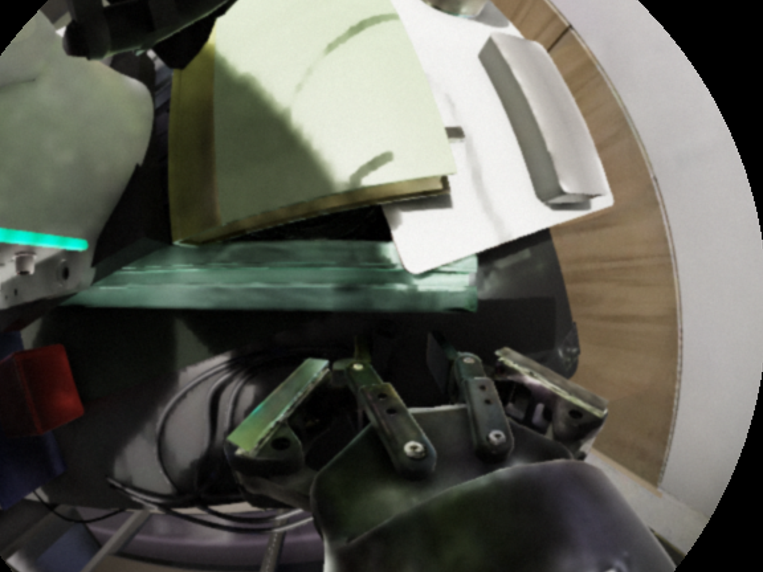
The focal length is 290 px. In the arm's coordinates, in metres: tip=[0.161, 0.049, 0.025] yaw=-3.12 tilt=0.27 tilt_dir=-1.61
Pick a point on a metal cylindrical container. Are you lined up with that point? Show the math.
Metal cylindrical container: pixel (452, 0)
Where the gripper would land: (388, 339)
Error right in the image ~ 0.059 m
Error up in the image ~ 0.262 m
Image right, in the arm's axes = (cos(yaw), sin(yaw)) = (cos(-3.12), sin(-3.12)) = (-1.000, -0.022)
Image up, in the arm's axes = (-sin(yaw), cos(yaw)) = (0.022, -1.000)
Move = error right * image right + error up * image up = 0.059 * (-1.000, -0.022) + 0.262 * (0.022, -1.000) = (-0.053, -0.263) m
Target = tip + move = (0.161, 0.049) + (-0.053, -0.263) = (0.108, -0.214) m
Length of the move = sqrt((-0.053)**2 + (-0.263)**2) = 0.268 m
Lined up (within 0.02 m)? 0.268 >= 0.02, so no
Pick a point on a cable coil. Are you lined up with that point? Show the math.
Cable coil: pixel (278, 351)
Where the gripper would land: (388, 339)
Error right in the image ~ -0.075 m
Error up in the image ~ -0.005 m
Image right, in the arm's axes = (cos(yaw), sin(yaw)) = (cos(-3.12), sin(-3.12)) = (-1.000, -0.022)
Image up, in the arm's axes = (-sin(yaw), cos(yaw)) = (0.022, -1.000)
Move = error right * image right + error up * image up = -0.075 * (-1.000, -0.022) + (-0.005) * (0.022, -1.000) = (0.075, 0.007) m
Target = tip + move = (0.161, 0.049) + (0.075, 0.007) = (0.236, 0.056) m
Length of the move = sqrt(0.075**2 + 0.007**2) = 0.075 m
Lined up (within 0.02 m)? 0.075 >= 0.02, so no
